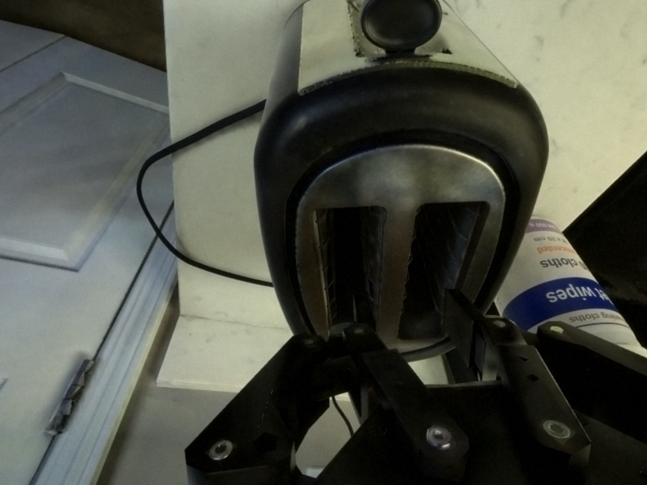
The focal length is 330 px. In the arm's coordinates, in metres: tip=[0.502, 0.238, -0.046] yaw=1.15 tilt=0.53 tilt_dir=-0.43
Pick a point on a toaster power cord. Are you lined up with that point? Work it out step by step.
Toaster power cord: at (231, 118)
Spot straight below the gripper: (397, 265)
Error right in the picture ≈ -0.129 m
Error up in the picture ≈ 0.010 m
Picture right, in the arm's axes = (cos(yaw), sin(yaw)) = (cos(1.15), sin(1.15)) = (0.408, 0.913)
Picture up, in the arm's axes = (-sin(yaw), cos(yaw)) = (-0.913, 0.408)
Move = error right × picture right + error up × picture up = -0.129 × (0.408, 0.913) + 0.010 × (-0.913, 0.408) = (-0.062, -0.114) m
New position = tip + move = (0.502, 0.238) + (-0.062, -0.114) = (0.440, 0.124) m
Length of the move = √((-0.062)² + (-0.114)²) = 0.130 m
Lined up (within 0.02 m)? 0.130 ≥ 0.02, so no
